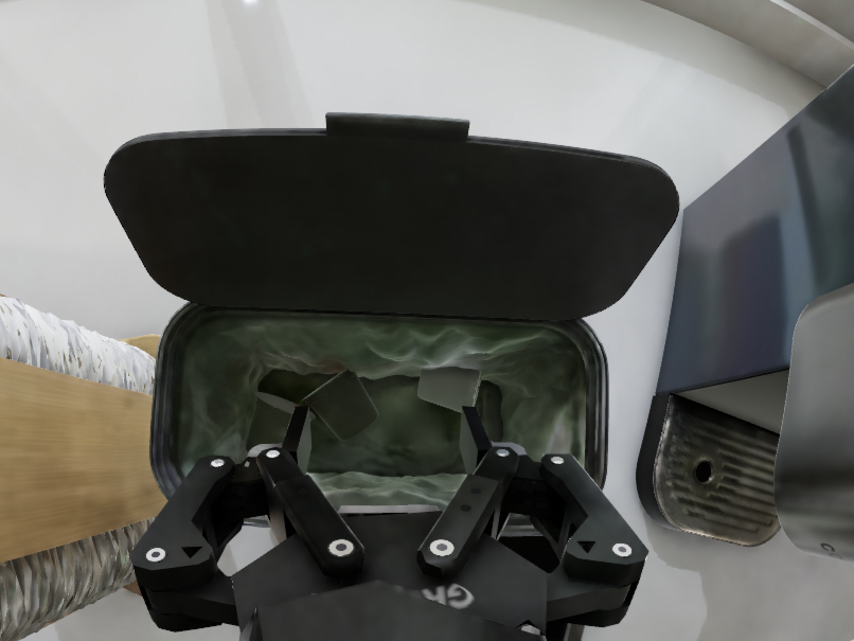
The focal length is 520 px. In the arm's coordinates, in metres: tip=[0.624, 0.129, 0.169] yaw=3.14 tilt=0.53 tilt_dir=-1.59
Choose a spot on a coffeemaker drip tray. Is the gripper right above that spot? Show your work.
Coffeemaker drip tray: pixel (731, 487)
Going straight down, the gripper lands at: (381, 428)
Gap right in the image ≈ 0.348 m
Gap up in the image ≈ -0.073 m
Image right, in the arm's axes = (cos(yaw), sin(yaw)) = (cos(3.14), sin(3.14)) = (-1.000, 0.002)
Image up, in the arm's axes = (-sin(yaw), cos(yaw)) = (-0.002, -1.000)
Move = gap right · image right + gap up · image up = 0.348 · (-1.000, 0.002) + (-0.073) · (-0.002, -1.000) = (-0.348, 0.074) m
Goal = tip + move = (0.624, 0.129) + (-0.348, 0.074) = (0.276, 0.203) m
Distance to move = √((-0.348)² + 0.074²) = 0.356 m
Lined up (within 0.02 m)? 0.356 ≥ 0.02, so no
